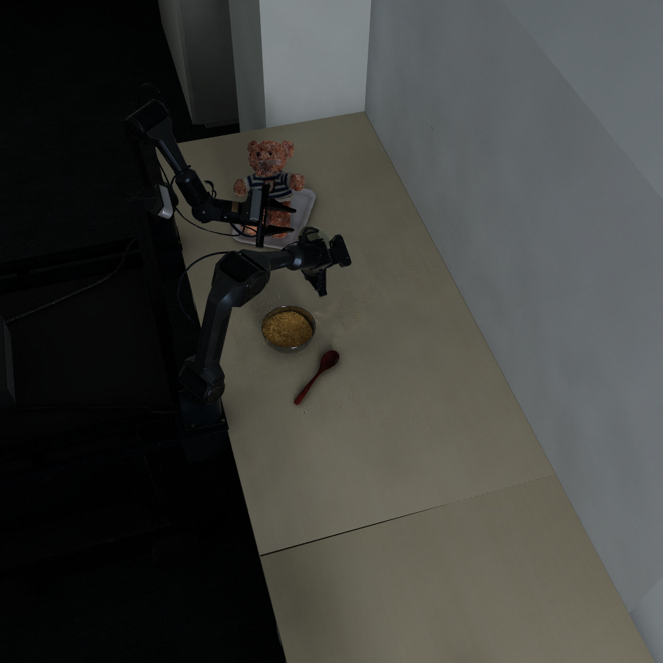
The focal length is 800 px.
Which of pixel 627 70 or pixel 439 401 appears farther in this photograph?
pixel 439 401

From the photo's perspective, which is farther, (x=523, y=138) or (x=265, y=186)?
(x=265, y=186)

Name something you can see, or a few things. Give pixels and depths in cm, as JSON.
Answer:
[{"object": "dark red spoon", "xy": [332, 360], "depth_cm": 202.4}, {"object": "orange-pink teddy bear", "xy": [263, 153], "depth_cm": 224.5}]

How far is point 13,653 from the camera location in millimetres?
2296

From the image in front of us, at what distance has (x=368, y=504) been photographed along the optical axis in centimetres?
178.8

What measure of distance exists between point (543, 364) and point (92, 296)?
46.76 inches

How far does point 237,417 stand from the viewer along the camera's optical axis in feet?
6.31

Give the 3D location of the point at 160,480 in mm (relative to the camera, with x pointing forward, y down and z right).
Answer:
(2369, 440, -507)

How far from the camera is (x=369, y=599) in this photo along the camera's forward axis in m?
1.66

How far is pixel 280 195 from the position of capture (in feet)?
7.53

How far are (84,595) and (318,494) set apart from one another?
1026 mm

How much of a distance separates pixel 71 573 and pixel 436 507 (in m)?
1.21

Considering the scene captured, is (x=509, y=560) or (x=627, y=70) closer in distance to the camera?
(x=627, y=70)

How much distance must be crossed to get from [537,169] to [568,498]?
2.430 ft

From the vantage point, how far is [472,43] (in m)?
1.77

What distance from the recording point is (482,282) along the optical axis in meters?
2.02

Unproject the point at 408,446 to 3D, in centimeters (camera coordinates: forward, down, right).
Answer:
(188.2, 27.1, 18.1)

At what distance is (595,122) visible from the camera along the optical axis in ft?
4.52
